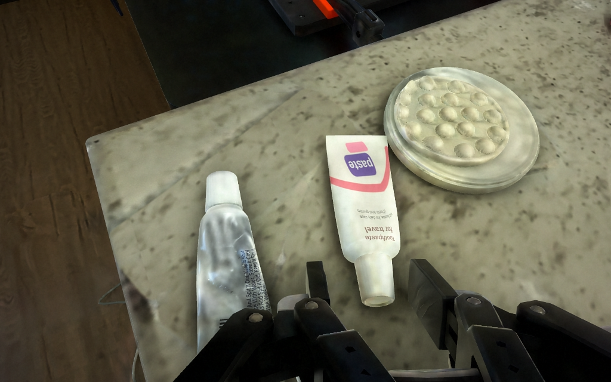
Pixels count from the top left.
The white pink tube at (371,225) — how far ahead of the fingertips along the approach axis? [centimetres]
0.6 centimetres
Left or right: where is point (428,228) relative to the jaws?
right
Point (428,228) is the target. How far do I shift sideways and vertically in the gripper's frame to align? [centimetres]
4.0 centimetres to the right, 1.4 centimetres up
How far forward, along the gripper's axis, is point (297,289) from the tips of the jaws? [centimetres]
0.8 centimetres
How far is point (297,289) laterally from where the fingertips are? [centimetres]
3.1 centimetres to the left
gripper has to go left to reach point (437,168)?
no
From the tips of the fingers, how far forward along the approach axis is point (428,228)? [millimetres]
28 millimetres
